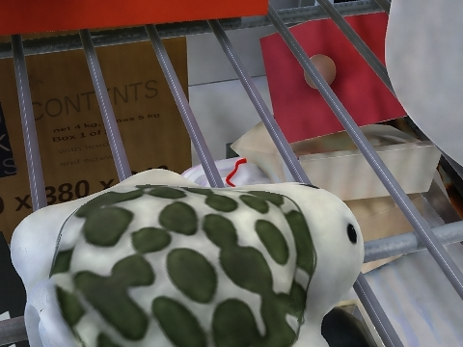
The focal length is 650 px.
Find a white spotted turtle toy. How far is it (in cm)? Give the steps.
Pixel: (112, 281)
Edges: (25, 306), (334, 306)
Size in pixels = 334 - 25 = 309 px
Actual size ≈ 5.0 cm
Distance from the camera = focal length * actual size / size in pixels = 650 * 5.0 / 309 = 10.5 cm
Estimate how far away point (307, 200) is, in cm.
11.7
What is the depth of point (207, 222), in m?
0.106
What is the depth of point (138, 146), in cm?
104.9
